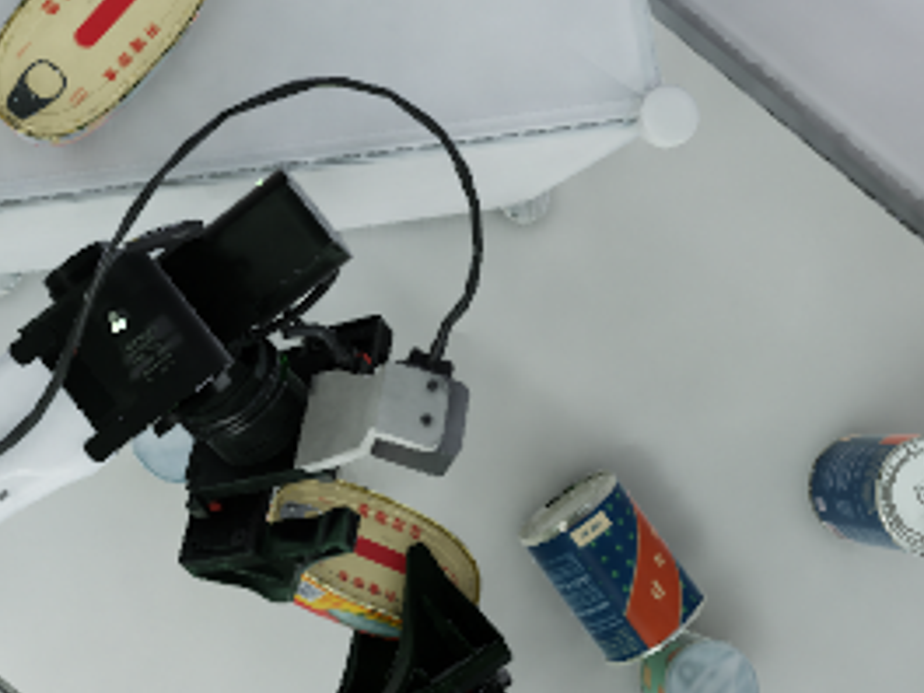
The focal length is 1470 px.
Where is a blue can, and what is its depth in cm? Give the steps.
Pixel: (621, 603)
Edge pixels: (556, 495), (667, 643)
Size in the image = sqrt((667 - 556)^2 + (643 - 495)^2) = 185 px
Physical size: about 13.5 cm
Depth = focal length * physical size / size in the image = 1470 * 13.5 / 185 = 107.3 cm
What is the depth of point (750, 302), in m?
1.151
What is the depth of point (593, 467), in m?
1.121
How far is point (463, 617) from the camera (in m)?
0.880
